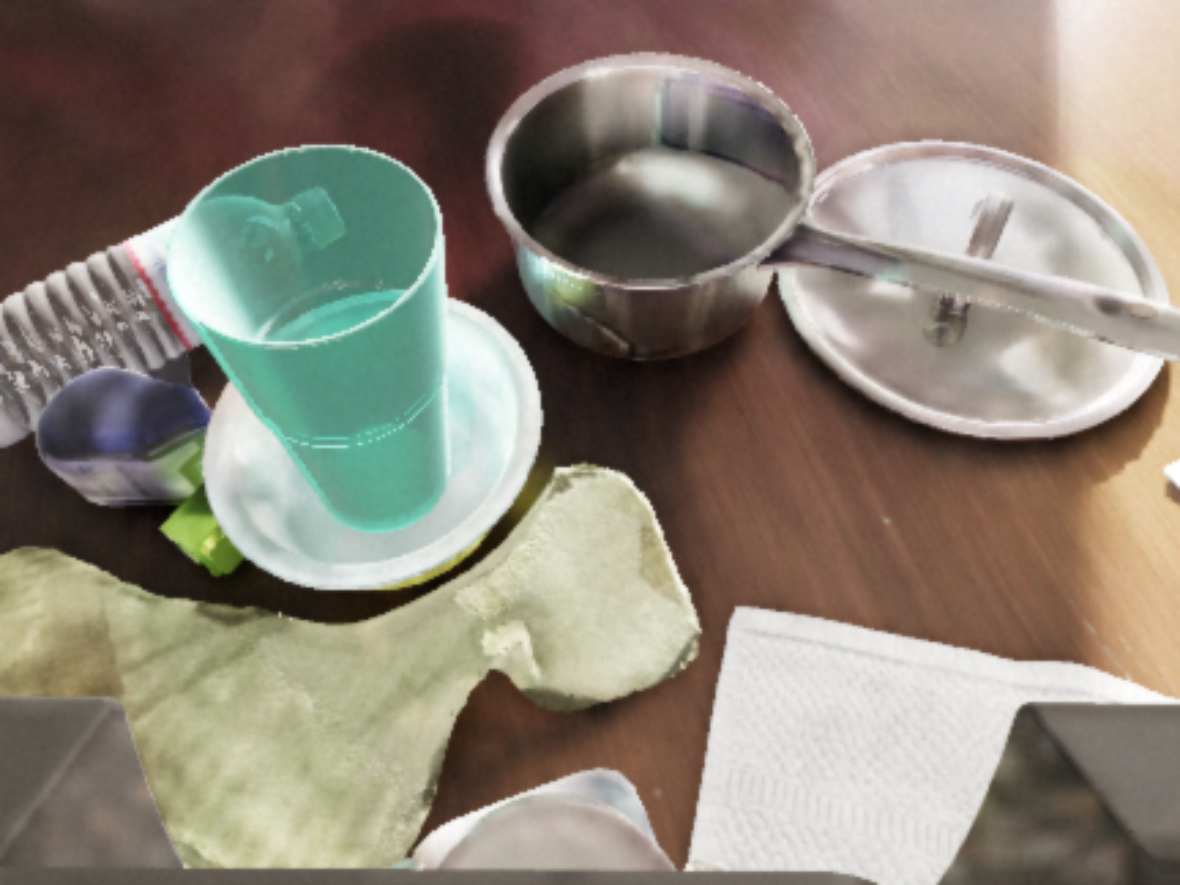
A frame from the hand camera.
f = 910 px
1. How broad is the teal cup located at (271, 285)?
About 0.083 m across.
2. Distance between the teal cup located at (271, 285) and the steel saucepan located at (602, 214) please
About 0.217 m, straight-line.
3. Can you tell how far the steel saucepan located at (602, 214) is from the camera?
I'd say 0.510 m.
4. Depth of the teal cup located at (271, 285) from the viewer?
That's 0.345 m.
